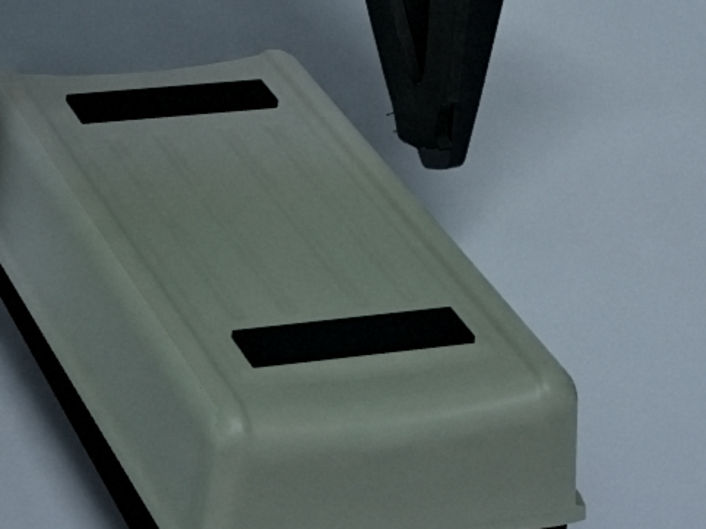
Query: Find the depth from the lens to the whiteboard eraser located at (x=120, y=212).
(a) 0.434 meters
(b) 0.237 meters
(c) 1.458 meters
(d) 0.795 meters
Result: (a) 0.434 meters
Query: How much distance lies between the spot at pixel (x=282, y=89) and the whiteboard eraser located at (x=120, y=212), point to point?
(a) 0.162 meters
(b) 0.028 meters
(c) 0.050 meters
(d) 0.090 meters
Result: (c) 0.050 meters
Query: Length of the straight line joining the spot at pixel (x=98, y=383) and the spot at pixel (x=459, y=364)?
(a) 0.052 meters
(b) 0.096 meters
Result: (a) 0.052 meters
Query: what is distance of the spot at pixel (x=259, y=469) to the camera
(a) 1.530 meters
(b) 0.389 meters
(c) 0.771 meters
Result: (b) 0.389 meters
